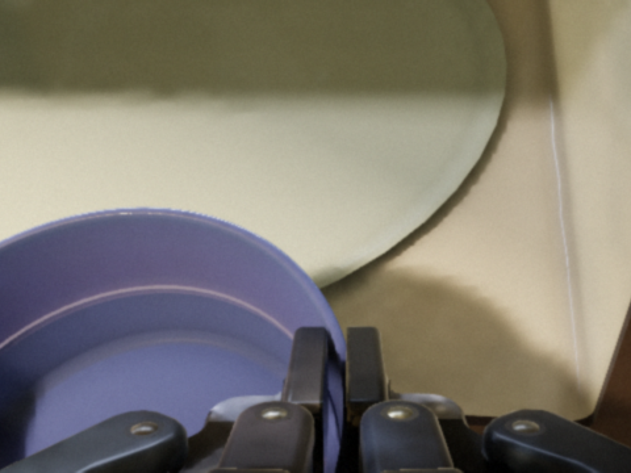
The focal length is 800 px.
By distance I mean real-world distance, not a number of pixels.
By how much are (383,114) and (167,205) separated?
4.00 inches

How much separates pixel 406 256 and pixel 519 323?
0.166 feet

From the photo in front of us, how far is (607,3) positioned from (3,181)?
251mm

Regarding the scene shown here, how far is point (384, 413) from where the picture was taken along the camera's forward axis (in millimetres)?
122

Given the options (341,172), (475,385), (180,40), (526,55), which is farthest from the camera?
(180,40)

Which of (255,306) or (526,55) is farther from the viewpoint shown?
(526,55)

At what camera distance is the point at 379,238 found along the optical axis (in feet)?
0.997

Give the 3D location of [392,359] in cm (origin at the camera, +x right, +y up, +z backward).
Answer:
(2.7, -4.3, -27.7)

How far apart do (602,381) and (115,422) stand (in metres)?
0.164

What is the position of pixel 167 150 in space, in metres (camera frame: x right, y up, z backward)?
(-0.064, 0.037, -0.351)

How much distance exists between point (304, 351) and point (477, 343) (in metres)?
0.140

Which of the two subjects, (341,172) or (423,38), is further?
(423,38)

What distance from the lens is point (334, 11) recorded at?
0.409 metres

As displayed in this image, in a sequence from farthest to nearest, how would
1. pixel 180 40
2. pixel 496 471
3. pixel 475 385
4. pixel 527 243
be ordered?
1. pixel 180 40
2. pixel 527 243
3. pixel 475 385
4. pixel 496 471

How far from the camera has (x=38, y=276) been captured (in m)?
0.195

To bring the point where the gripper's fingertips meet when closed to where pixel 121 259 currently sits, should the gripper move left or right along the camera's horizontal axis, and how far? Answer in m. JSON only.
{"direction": "left", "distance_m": 0.052}

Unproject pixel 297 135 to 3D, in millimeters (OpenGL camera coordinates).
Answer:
(-8, 44, -349)

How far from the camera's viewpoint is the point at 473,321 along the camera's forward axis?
0.932 ft

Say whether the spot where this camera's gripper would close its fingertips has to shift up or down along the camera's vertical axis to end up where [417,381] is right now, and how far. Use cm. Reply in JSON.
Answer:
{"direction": "down", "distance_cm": 2.1}

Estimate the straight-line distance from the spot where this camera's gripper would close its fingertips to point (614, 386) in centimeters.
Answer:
10.3

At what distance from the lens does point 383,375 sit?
14.2cm

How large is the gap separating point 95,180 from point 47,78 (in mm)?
83

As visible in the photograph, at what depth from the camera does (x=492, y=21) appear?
38.5 centimetres

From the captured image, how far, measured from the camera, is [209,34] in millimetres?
406

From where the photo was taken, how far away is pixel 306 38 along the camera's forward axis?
0.396 metres

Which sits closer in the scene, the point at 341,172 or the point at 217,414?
the point at 217,414

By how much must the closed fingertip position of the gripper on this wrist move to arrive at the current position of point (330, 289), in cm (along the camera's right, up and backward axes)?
(0.1, 0.9, -13.0)
